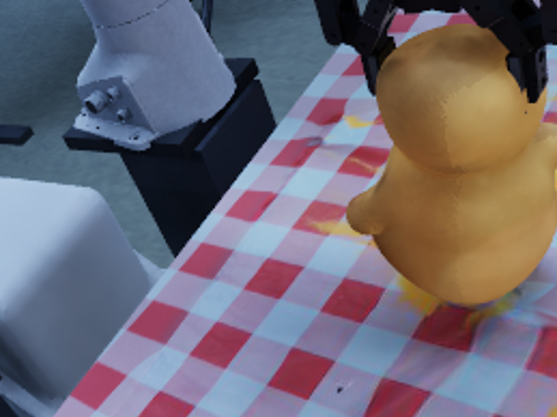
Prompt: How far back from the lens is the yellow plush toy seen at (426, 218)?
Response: The yellow plush toy seen at (426, 218) sits about 512 millimeters away.

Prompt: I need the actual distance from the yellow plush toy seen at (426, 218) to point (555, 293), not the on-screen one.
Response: The distance is about 148 millimeters.

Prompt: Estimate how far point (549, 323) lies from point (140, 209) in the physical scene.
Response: That's roughly 1682 millimeters.

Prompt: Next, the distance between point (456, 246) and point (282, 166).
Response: Roughly 335 millimeters.

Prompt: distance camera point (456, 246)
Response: Somewhere near 514 millimeters.

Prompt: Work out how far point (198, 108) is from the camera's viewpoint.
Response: About 911 millimeters.

